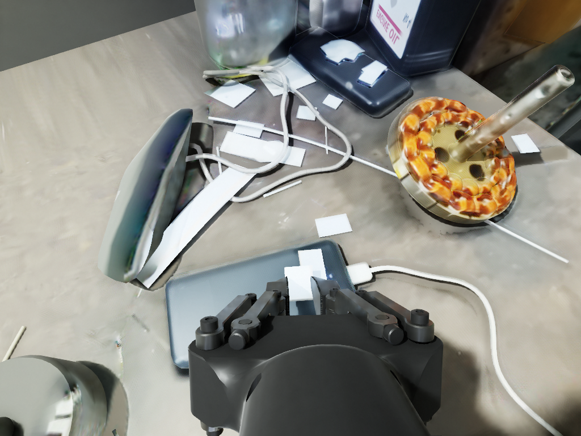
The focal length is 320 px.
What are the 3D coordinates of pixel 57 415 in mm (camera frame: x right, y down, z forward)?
(-128, 109, 175)

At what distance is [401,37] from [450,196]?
0.703ft

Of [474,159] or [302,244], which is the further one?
[474,159]

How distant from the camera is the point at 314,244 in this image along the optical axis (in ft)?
0.870

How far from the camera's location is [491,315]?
0.795 feet

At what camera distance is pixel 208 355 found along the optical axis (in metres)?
0.108

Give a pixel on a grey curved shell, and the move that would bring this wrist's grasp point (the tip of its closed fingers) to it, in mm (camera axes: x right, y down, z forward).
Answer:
(129, 226), offset (-125, -39, 2)

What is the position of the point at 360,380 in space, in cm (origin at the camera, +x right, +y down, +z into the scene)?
(1.6, 3.8, 7.4)

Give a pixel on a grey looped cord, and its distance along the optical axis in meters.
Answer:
(236,72), 0.361 meters

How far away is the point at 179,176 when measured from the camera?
287mm

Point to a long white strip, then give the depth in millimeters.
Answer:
(154, 267), 261 millimeters

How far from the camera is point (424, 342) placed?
0.113 meters

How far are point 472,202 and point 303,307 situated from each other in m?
0.166

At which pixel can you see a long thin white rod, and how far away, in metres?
(527, 242), 0.281 metres

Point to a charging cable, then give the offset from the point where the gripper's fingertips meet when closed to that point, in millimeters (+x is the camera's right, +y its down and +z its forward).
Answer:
(363, 274), offset (53, 0, 22)

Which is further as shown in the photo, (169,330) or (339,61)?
(339,61)

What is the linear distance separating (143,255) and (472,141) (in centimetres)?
27.8

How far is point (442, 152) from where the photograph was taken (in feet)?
0.945

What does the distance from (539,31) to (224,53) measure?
1.614 feet

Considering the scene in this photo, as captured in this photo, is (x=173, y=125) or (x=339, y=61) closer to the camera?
(x=173, y=125)

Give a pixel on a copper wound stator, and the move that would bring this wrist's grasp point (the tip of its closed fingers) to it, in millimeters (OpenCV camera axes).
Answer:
(481, 173), offset (169, -86, 59)

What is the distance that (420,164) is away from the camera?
266 mm

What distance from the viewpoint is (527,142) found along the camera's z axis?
0.341 metres
